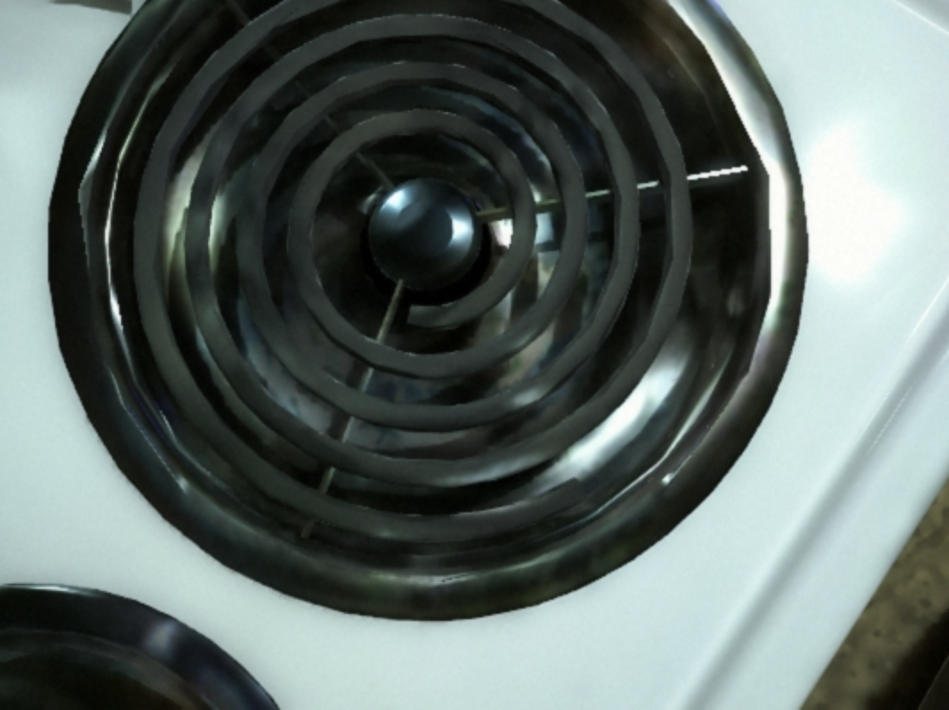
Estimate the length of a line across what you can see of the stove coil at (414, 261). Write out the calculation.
Physical size ≈ 16.2 cm
Edges: (158, 135), (644, 374)
Apparent size = sqrt((644 - 158)^2 + (374 - 135)^2) = 542 px
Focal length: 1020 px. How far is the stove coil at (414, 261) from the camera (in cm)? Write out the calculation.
Depth = focal length * physical size / apparent size = 1020 * 16.2 / 542 = 30.5 cm
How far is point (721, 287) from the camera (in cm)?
31.9
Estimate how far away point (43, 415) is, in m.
0.31
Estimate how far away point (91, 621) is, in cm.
29.8
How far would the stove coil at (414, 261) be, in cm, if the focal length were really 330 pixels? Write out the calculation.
Depth = focal length * physical size / apparent size = 330 * 16.2 / 542 = 9.9 cm
